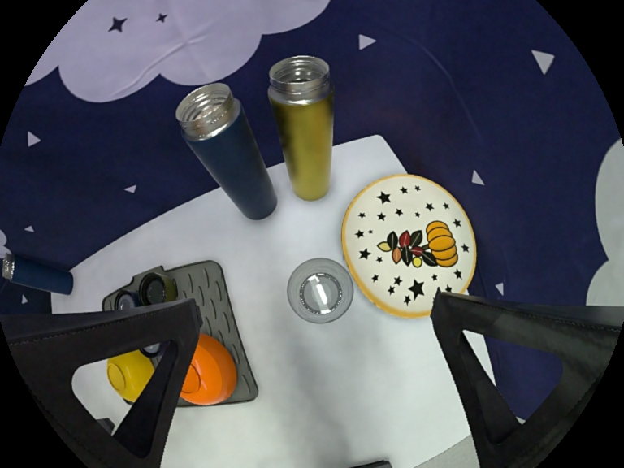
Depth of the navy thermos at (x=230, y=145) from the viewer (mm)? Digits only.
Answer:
186
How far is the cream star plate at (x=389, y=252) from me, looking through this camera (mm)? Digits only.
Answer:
317
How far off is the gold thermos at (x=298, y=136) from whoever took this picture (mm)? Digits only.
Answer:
210
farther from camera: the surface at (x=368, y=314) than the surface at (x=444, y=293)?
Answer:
yes
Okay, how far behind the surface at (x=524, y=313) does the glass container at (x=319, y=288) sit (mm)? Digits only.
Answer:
271
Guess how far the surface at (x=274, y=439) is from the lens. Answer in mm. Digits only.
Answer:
236
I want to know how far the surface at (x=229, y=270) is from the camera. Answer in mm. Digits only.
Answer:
325
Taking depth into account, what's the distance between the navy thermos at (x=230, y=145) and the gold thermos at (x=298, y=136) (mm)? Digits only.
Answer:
69
